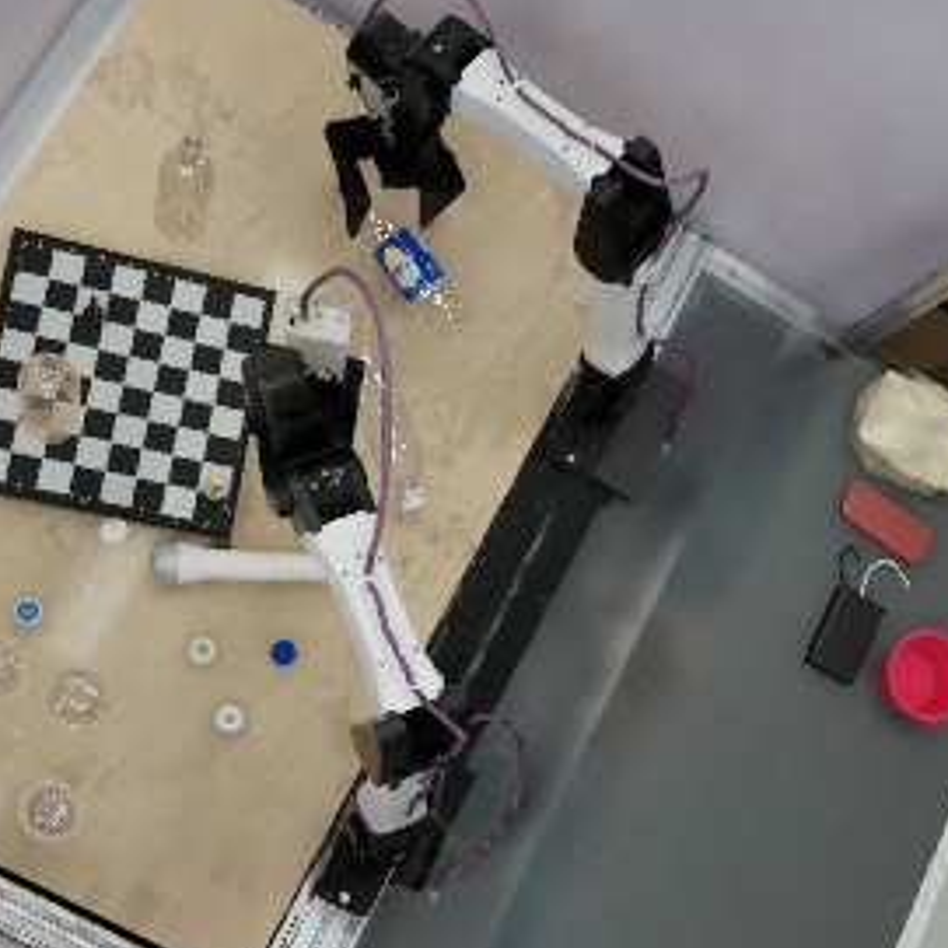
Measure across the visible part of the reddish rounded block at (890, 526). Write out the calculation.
Physical span ≈ 14.0 cm
Opposite edges: (844, 493), (926, 552)
Span in pixels = √((926 - 844)² + (552 - 493)²) = 101 px
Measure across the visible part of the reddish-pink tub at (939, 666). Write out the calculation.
Physical span ≈ 12.0 cm
Opposite edges: (921, 630), (921, 720)
Span in pixels = 720 - 630 = 90 px
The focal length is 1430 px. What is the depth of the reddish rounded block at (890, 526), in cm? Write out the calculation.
Depth = focal length × physical span / span in pixels = 1430 × 14.0 / 101 = 198.2 cm
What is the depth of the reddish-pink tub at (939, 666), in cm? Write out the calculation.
Depth = focal length × physical span / span in pixels = 1430 × 12.0 / 90 = 190.7 cm
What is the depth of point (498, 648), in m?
1.774
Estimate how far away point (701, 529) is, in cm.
186.6
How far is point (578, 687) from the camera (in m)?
1.793
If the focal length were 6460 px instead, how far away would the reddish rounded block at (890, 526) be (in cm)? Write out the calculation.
Depth = focal length × physical span / span in pixels = 6460 × 14.0 / 101 = 895.4 cm
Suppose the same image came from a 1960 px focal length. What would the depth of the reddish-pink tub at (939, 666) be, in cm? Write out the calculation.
Depth = focal length × physical span / span in pixels = 1960 × 12.0 / 90 = 261.3 cm
